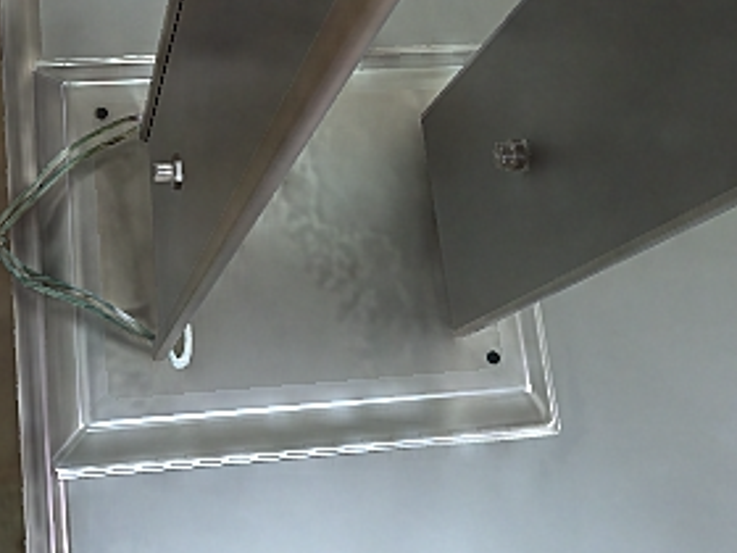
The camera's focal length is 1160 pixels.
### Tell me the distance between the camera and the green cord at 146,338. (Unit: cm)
approximately 61.0 centimetres

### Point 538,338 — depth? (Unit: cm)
approximately 70.1 centimetres

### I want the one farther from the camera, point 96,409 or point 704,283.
point 704,283

